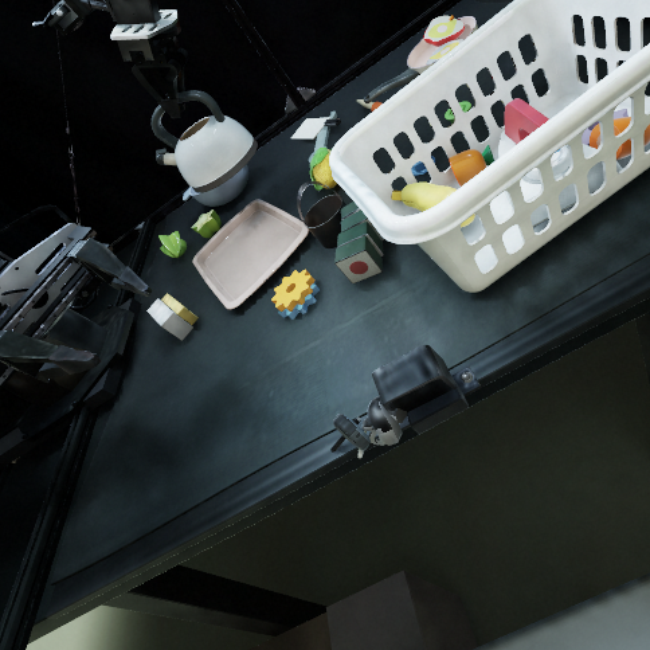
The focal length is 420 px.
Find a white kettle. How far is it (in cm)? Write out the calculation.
Pixel: (207, 138)
Edge pixels: (174, 165), (222, 112)
Apparent span = sqrt((222 - 174)^2 + (165 - 112)^2) = 72 px
Real span ≈ 10.5 cm
Depth = focal length * real span / apparent span = 420 * 10.5 / 72 = 61.2 cm
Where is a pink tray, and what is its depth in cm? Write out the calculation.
Pixel: (263, 241)
Edge pixels: (209, 288), (285, 212)
Apparent span = sqrt((285 - 209)^2 + (288 - 212)^2) = 107 px
Real span ≈ 15.2 cm
Depth = focal length * real span / apparent span = 420 * 15.2 / 107 = 59.7 cm
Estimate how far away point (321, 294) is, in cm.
46.7
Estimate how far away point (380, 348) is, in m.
0.37
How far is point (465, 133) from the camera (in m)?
0.44
